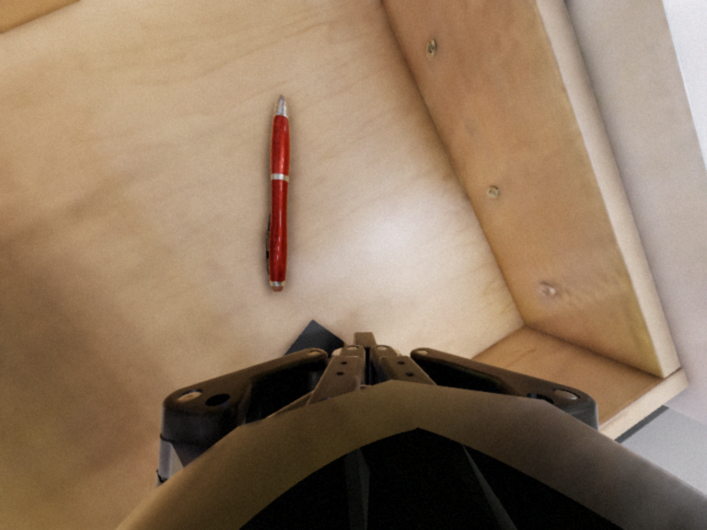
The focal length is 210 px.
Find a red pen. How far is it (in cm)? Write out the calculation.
Pixel: (281, 248)
Edges: (275, 291), (280, 93)
Span in pixels = √((280 - 275)² + (291 - 93)²) = 198 px
Actual span ≈ 13.4 cm
Depth = focal length × actual span / span in pixels = 210 × 13.4 / 198 = 14.2 cm
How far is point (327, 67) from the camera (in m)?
0.15
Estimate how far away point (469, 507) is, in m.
0.02
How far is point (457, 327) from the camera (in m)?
0.19
